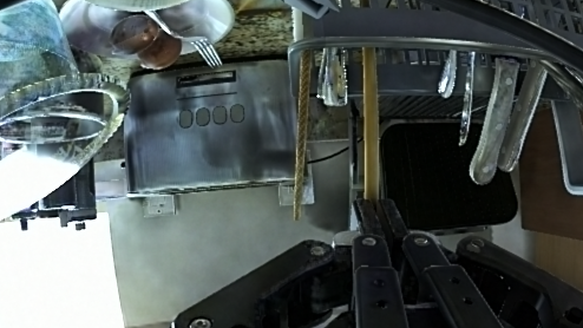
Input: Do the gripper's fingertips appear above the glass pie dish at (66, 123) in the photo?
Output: no
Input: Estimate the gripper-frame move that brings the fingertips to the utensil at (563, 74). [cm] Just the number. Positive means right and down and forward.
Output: [+12.6, -7.6, +4.4]
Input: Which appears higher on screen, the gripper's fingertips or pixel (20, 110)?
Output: pixel (20, 110)
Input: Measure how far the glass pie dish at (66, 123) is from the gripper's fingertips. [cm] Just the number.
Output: 28.2
